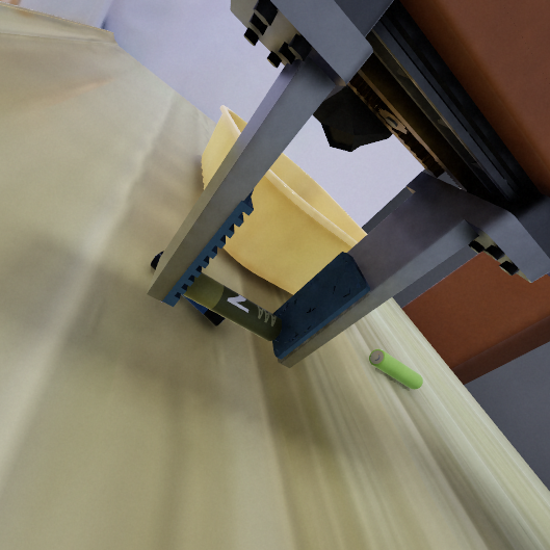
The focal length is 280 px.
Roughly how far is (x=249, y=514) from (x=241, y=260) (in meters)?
0.139

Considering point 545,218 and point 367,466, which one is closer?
point 545,218

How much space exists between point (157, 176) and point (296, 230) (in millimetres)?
119

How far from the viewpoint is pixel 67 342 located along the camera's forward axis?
0.075 meters

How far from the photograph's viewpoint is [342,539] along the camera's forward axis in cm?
10.3

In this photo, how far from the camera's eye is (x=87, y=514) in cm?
5.5

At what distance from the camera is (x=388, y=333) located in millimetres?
348

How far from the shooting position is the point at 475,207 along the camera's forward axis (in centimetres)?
8.4

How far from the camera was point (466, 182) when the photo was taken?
3.63 inches

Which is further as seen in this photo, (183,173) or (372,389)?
(183,173)

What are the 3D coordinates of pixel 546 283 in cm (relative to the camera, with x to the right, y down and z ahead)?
(39.2, 1.3, 51.2)

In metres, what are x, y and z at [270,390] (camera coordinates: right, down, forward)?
(-0.004, 0.053, 0.130)

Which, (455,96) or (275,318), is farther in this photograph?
(275,318)

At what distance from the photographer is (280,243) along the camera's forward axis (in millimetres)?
186

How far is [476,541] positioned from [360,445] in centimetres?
8.1

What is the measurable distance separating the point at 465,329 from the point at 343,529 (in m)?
0.533

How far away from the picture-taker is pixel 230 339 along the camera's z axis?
13.4cm
